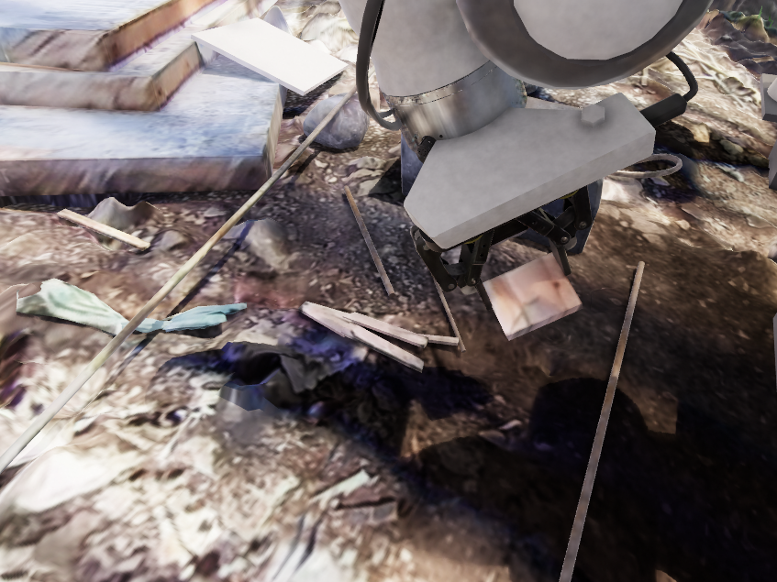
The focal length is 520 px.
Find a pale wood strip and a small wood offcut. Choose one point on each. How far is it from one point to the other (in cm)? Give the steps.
Pale wood strip: at (355, 332), depth ≈ 58.8 cm
Small wood offcut: at (535, 306), depth ≈ 44.6 cm
Gap across the image ≈ 17.5 cm
Depth gap = 58.8 − 44.6 = 14.2 cm
Straight-line distance = √(gap across the image² + depth gap²) = √(17.5² + 14.2²) = 22.5 cm
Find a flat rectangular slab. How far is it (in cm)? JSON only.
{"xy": [158, 69], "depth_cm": 85.8}
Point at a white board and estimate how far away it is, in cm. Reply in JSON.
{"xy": [273, 55], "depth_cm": 105.7}
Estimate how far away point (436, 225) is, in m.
0.291
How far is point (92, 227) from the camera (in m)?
0.727
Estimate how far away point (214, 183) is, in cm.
77.6
